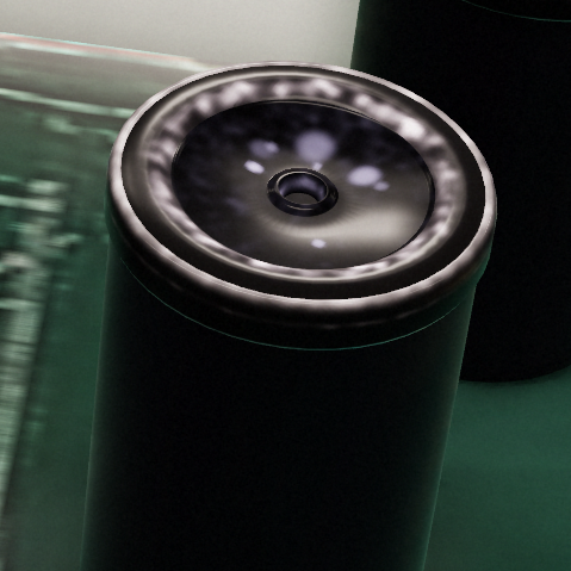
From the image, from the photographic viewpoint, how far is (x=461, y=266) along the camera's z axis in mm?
524

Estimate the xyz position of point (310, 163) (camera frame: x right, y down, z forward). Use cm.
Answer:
(0.4, -2.0, 54.4)

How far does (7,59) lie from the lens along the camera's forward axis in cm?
71.4

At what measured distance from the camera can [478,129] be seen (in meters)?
0.610

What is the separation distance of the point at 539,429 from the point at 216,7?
14.4 centimetres

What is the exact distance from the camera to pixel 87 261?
667mm

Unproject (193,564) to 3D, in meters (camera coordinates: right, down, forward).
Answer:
(-0.015, 0.046, 0.555)

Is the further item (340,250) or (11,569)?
(11,569)

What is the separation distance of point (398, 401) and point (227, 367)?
0.030m

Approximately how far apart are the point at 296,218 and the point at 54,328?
0.419 feet

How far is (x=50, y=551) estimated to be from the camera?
60.6cm

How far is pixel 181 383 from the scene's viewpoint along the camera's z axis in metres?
0.532

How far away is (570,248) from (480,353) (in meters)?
0.029

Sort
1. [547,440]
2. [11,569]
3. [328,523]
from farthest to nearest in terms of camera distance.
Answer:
[547,440] > [11,569] > [328,523]

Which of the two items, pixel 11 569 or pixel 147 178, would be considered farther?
pixel 11 569

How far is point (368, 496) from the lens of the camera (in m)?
0.547

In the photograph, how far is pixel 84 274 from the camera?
2.177 feet

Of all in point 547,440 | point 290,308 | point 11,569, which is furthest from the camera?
point 547,440

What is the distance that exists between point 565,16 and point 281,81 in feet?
0.208

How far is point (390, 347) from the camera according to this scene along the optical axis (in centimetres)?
52.5

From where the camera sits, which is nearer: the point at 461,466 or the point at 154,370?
the point at 154,370

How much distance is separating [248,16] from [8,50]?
0.055 meters

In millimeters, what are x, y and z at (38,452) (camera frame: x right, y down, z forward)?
(-46, 31, 624)
